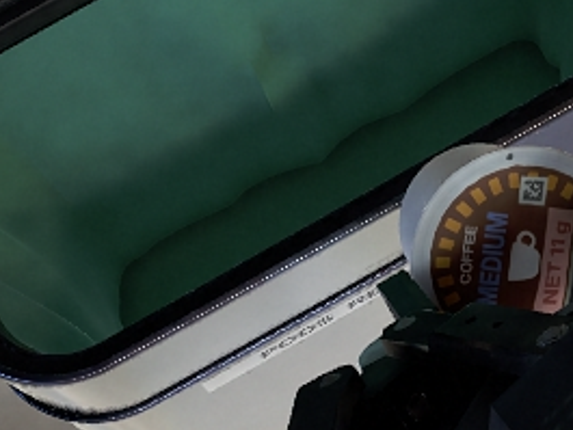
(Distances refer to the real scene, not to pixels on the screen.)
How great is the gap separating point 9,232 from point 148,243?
122 millimetres

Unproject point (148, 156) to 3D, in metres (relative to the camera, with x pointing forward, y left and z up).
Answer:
(0.570, 0.050, 0.021)

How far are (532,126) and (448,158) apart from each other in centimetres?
6.4

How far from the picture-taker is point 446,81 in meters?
0.64

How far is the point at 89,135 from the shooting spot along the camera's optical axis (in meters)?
0.54

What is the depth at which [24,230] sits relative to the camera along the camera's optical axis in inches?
20.97

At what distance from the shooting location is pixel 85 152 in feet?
1.80

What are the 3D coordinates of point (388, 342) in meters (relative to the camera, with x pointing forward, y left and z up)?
(0.307, -0.020, -0.025)

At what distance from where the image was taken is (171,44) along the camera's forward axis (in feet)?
1.69

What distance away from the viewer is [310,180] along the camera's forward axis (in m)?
0.64

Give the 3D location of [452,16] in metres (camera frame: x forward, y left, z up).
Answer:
(0.591, -0.062, 0.074)

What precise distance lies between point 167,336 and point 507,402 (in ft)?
0.69

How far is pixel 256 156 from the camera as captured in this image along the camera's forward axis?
2.018ft

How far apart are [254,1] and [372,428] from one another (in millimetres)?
241

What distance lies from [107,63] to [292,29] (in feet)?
0.23

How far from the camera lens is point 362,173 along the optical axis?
0.63 m

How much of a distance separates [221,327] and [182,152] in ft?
0.48

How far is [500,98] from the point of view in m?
0.63
